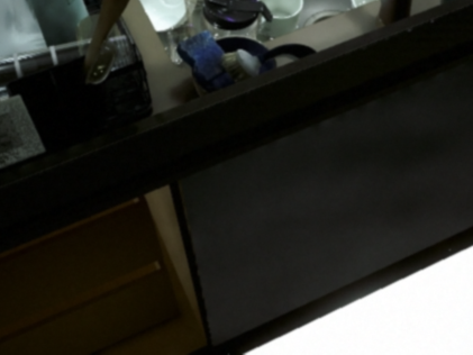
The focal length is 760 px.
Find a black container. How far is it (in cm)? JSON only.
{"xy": [42, 83], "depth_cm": 108.2}
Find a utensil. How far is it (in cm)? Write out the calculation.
Location: (99, 71)
Edges: (93, 84), (113, 43)
Size in pixels = √((113 - 93)² + (84 - 43)²) = 46 px
Actual size ≈ 6.2 cm
Depth = focal length × actual size / size in pixels = 760 × 6.2 / 46 = 102.4 cm
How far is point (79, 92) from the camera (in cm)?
107.1
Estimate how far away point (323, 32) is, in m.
1.25
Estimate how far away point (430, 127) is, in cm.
139.1
